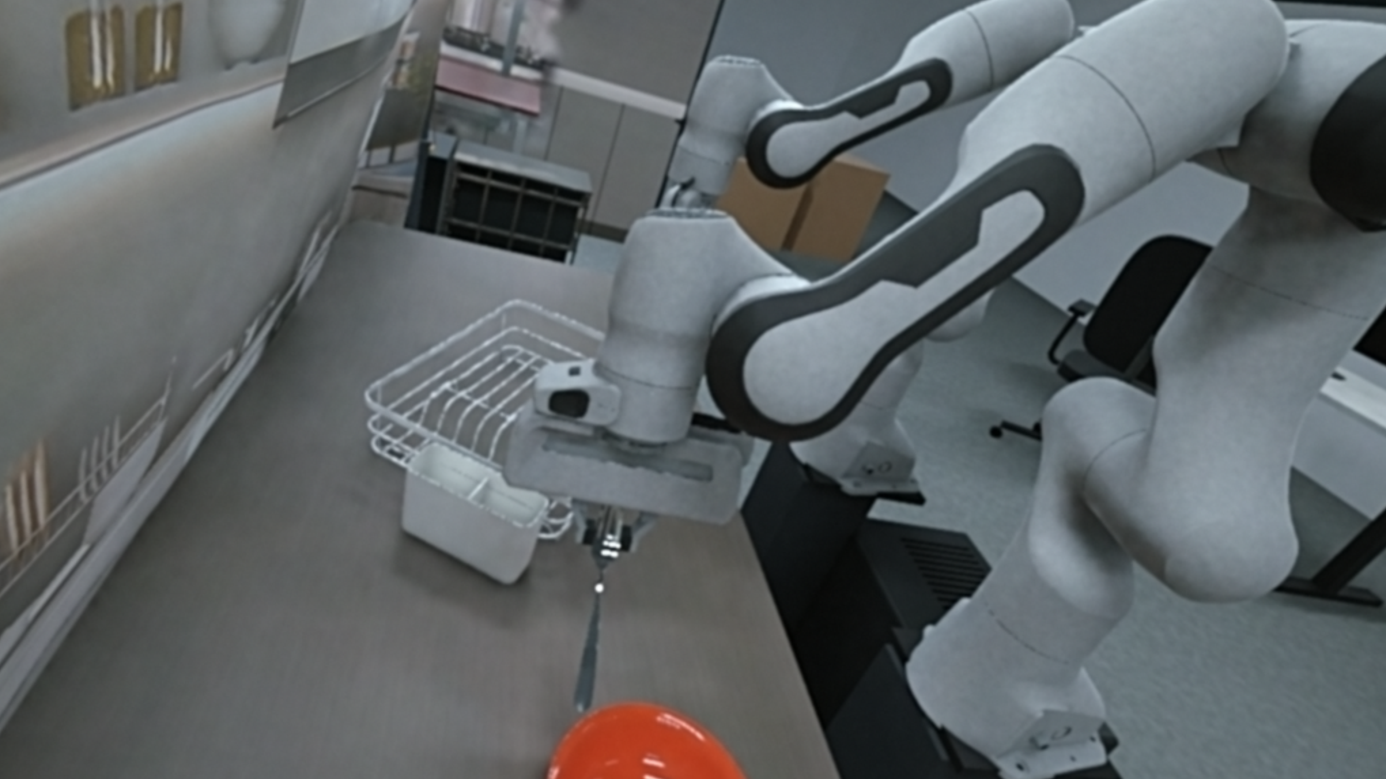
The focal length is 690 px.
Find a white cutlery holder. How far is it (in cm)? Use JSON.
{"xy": [450, 487], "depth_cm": 78.9}
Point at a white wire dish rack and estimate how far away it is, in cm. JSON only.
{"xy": [456, 447], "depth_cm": 77.6}
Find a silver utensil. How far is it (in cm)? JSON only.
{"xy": [586, 680], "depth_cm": 55.5}
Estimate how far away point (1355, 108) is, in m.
0.405
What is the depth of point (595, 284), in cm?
155.3
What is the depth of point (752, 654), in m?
0.767
